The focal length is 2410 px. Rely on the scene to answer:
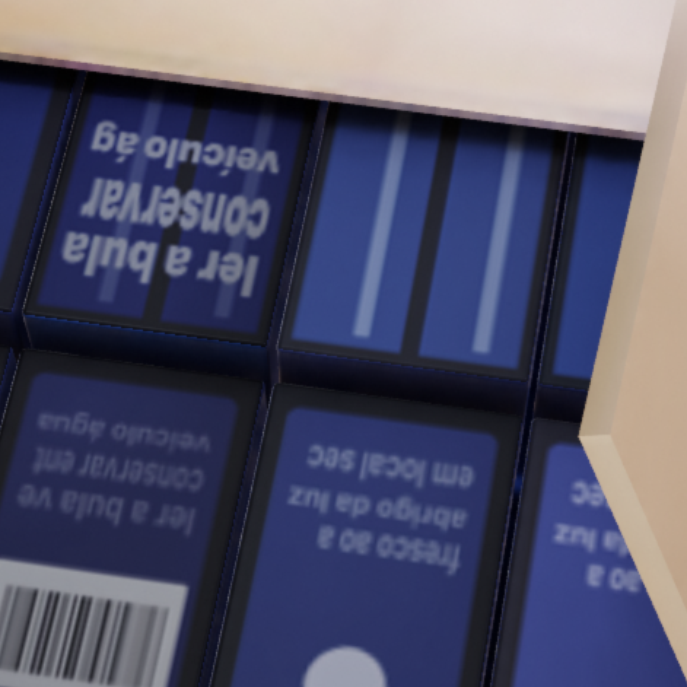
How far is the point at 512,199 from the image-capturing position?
0.400 metres

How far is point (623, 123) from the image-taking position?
0.394m

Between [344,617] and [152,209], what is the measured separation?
3.04 inches

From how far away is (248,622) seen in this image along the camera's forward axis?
14.76 inches

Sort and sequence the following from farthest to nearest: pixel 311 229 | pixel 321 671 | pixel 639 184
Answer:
pixel 311 229, pixel 321 671, pixel 639 184

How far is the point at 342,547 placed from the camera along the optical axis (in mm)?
380

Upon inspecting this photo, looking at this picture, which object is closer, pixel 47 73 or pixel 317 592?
pixel 317 592

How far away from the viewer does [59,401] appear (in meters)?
0.393

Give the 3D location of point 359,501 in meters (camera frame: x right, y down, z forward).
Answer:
(0.003, 0.025, 0.383)

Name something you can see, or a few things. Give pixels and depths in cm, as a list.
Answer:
- dark blue box [320,552]: 38.0 cm

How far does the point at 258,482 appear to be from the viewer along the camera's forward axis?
0.385 meters

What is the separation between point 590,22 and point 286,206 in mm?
59

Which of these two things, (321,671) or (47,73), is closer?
(321,671)

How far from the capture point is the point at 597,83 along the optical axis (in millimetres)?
397

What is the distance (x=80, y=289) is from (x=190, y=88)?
4.2 centimetres

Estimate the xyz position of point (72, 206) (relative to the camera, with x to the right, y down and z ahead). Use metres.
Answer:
(-0.045, -0.023, 0.402)

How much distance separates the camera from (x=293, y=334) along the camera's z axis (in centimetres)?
39.0

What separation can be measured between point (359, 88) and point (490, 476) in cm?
6.8
